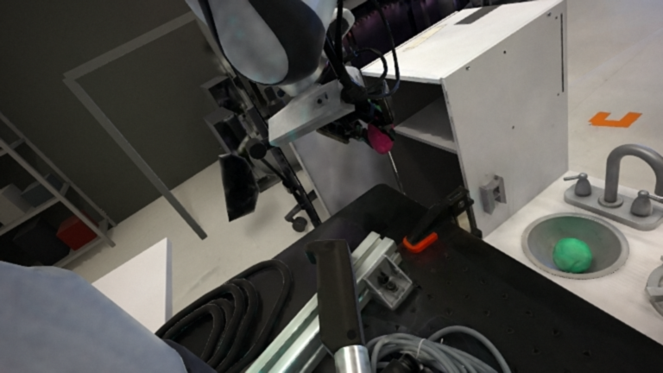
What distance separates the tap spout at [636, 150] from the camera? Tell me briefly. -> Depth: 535 mm.
What distance separates the green lumpy ball at [574, 251] from the camera? Tell me briefly. -> Depth: 623 mm.
What distance separates the coiled gray cable at [445, 356] from the camera? Tell me briefly. -> Depth: 290 mm.
